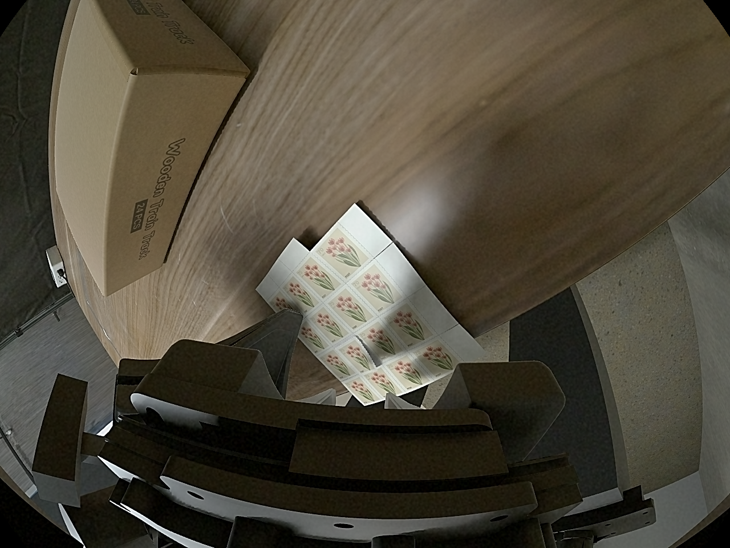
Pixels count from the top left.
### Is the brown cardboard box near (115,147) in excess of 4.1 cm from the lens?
Yes

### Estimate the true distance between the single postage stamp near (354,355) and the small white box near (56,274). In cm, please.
Approx. 106.0 cm

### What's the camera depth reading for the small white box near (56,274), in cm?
Approx. 59.2 cm

